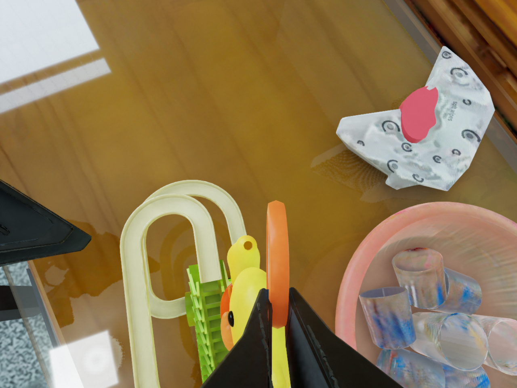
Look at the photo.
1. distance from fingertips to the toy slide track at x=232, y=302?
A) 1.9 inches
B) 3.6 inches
B
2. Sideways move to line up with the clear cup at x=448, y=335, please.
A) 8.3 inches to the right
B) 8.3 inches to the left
A
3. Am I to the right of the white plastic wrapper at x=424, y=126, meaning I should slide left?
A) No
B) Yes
A
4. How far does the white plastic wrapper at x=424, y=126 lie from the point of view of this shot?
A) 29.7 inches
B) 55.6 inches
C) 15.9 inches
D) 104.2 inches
C
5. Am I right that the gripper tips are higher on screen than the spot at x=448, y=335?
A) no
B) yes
B
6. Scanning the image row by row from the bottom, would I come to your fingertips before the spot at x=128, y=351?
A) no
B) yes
A
